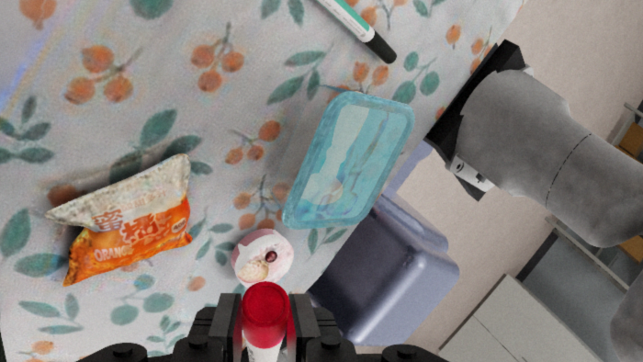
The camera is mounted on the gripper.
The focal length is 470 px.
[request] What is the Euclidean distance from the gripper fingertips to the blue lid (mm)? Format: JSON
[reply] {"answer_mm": 300}
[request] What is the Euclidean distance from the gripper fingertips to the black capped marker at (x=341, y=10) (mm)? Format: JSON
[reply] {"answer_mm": 296}
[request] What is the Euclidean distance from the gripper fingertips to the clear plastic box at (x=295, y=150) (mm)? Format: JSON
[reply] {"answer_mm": 289}
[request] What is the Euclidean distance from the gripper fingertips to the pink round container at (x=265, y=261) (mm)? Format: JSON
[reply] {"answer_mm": 325}
